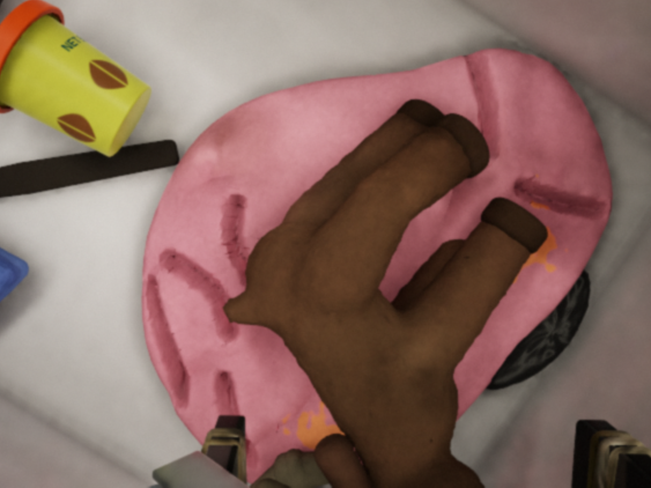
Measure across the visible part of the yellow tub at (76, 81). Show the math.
Actual size ~ 3.8 cm
Endpoints: (53, 128), (94, 47)
Apparent size = sqrt((94 - 53)**2 + (128 - 47)**2) = 91 px
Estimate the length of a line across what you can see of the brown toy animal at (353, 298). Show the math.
Actual size ~ 9.4 cm
Endpoints: (245, 271), (481, 330)
Apparent size = sqrt((481 - 245)**2 + (330 - 271)**2) = 243 px
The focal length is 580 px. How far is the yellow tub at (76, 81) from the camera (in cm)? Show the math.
Distance = focal length * actual size / apparent size = 580 * 3.8 / 91 = 24.2 cm
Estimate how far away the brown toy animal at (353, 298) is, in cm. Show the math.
Distance = focal length * actual size / apparent size = 580 * 9.4 / 243 = 22.4 cm
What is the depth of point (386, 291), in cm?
25.8
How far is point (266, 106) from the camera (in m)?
0.258
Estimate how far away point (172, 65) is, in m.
0.270
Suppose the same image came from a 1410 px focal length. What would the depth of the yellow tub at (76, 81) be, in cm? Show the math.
Distance = focal length * actual size / apparent size = 1410 * 3.8 / 91 = 58.9 cm
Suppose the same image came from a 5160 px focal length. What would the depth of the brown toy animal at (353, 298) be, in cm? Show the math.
Distance = focal length * actual size / apparent size = 5160 * 9.4 / 243 = 199.6 cm
